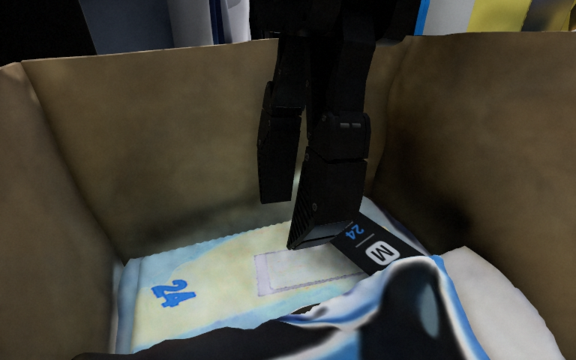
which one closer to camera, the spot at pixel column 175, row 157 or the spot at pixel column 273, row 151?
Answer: spot at pixel column 273, row 151
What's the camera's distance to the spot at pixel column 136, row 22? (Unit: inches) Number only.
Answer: 65.1
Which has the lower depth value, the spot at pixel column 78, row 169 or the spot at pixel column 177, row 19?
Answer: spot at pixel column 78, row 169
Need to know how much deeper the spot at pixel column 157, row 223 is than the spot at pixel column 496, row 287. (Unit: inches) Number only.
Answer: 2.6
